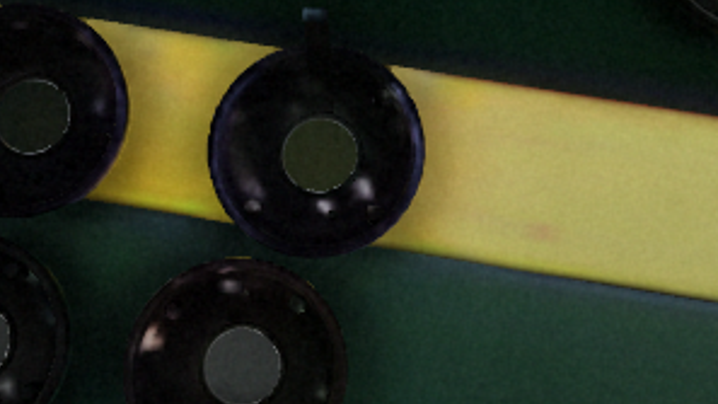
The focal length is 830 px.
how far away is the spot at [291, 383] from the camera in this shot
Tell me briefly. -> 16.8 cm or so.
Need depth of the spot at [334, 223] from the camera. Tell me briefly. -> 17.0 cm, roughly.
What's the 3D distance the spot at [39, 20] to the spot at [334, 223]? Tell me briefly. -> Around 7.3 cm, point to point.
What is the distance between the camera and the spot at [385, 1]? Tell me briefly. -> About 18.2 cm from the camera.
